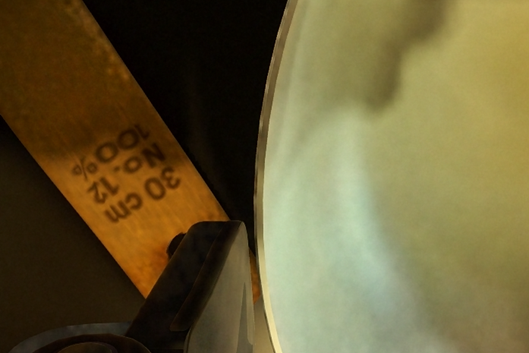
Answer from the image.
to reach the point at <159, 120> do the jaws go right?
no
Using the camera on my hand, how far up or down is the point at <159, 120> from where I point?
up 0.011 m
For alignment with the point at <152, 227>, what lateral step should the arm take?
left 0.045 m
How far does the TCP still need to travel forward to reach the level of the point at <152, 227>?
about 0.047 m
